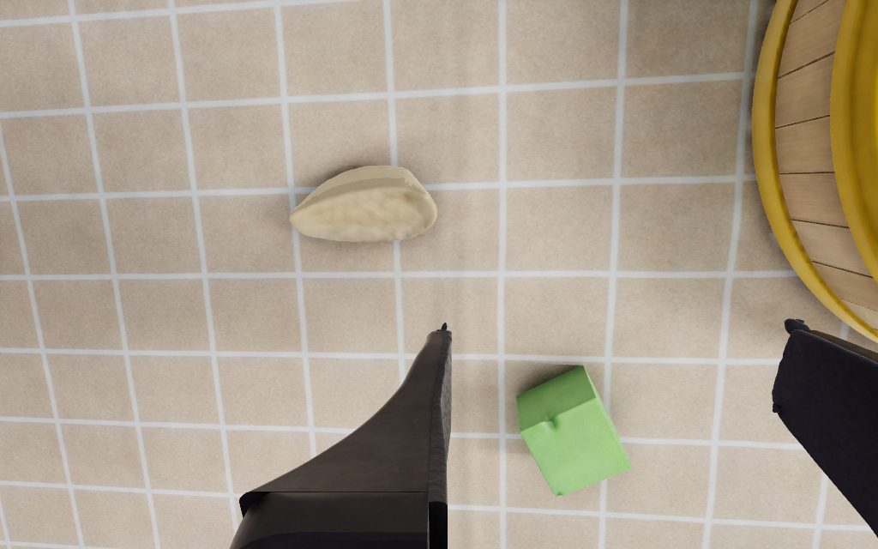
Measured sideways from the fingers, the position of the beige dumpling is 7.5 centimetres to the left.
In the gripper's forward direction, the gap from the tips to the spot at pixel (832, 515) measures 5.3 centimetres.
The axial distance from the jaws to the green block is 4.6 centimetres.
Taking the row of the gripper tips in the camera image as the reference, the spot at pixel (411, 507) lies below it.
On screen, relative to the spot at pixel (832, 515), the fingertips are higher.
